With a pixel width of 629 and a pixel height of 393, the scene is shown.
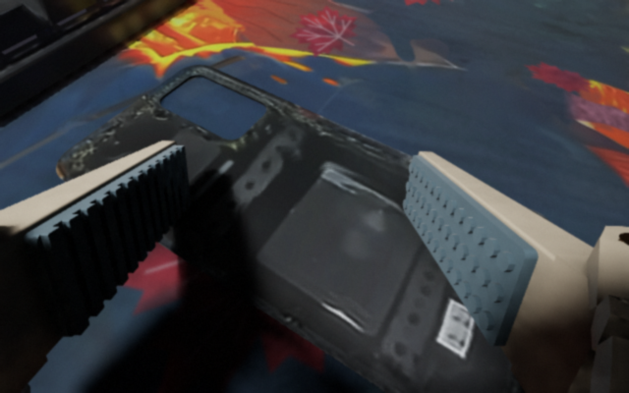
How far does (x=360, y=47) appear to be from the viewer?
0.16 m

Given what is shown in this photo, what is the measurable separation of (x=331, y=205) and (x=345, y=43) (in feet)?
0.32

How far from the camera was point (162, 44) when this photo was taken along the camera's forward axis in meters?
0.15

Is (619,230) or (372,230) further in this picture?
(372,230)

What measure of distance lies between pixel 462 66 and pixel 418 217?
4.14 inches

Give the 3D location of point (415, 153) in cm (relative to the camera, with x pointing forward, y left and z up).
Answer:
(12.1, -3.9, 1.6)

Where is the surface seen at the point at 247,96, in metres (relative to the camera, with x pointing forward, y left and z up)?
(0.133, 0.028, 0.042)

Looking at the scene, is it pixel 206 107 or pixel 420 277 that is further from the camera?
pixel 206 107

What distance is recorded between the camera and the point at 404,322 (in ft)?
0.28

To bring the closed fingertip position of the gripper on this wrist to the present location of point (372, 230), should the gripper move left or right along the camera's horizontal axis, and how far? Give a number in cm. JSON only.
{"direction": "right", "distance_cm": 2.4}

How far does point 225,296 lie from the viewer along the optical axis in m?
0.09

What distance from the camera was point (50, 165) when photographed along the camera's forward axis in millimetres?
110

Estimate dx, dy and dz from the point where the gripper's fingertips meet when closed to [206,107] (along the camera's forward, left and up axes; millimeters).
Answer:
(23, 39, 28)

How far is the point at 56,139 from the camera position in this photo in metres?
0.12

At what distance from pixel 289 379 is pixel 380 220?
0.173ft

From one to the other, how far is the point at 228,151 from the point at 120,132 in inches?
1.66

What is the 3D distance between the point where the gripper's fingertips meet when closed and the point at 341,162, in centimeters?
1.8

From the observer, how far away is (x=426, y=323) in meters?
0.09

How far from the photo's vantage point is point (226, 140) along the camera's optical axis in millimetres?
118

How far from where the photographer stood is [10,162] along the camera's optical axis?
0.11 meters

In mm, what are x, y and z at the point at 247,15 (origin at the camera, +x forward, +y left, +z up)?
(170, 36, 98)

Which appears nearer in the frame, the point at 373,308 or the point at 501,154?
the point at 373,308

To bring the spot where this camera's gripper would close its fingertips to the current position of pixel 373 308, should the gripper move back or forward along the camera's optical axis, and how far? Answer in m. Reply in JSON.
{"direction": "back", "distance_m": 0.019}

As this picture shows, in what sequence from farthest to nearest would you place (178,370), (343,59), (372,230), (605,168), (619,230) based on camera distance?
(343,59) > (605,168) > (372,230) > (178,370) > (619,230)

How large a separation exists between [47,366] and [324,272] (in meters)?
0.07

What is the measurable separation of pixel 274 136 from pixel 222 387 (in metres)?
0.08

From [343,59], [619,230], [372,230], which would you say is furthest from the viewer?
[343,59]
